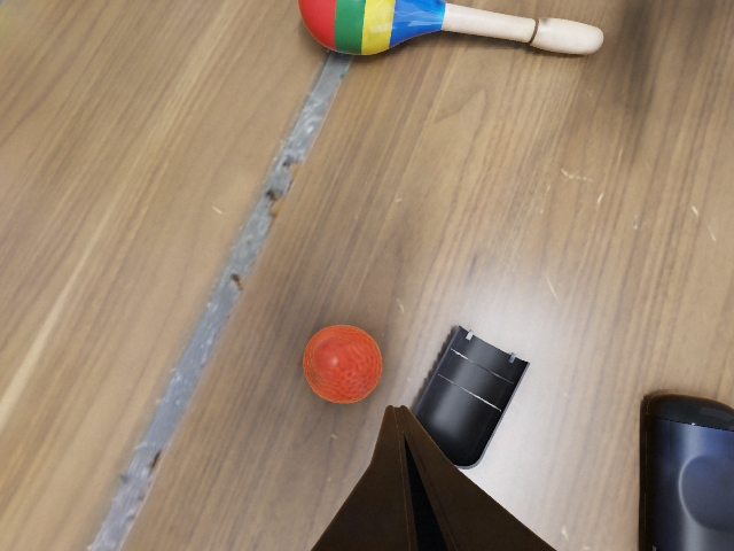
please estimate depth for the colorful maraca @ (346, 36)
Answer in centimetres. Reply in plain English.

The z-distance from the camera to the colorful maraca @ (346, 36) is 23.5cm.

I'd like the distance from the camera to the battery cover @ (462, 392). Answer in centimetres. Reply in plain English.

Along the camera's viewing axis, the battery cover @ (462, 392) is 22.0cm out.

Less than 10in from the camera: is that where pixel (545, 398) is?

Yes.

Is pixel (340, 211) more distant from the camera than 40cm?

No.

